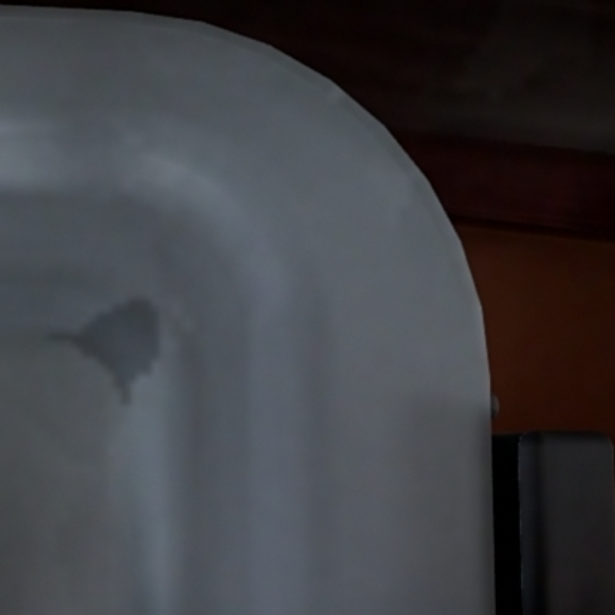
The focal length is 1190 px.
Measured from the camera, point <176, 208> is 0.125m away.
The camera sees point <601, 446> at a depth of 0.124m.
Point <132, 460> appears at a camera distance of 0.117m.
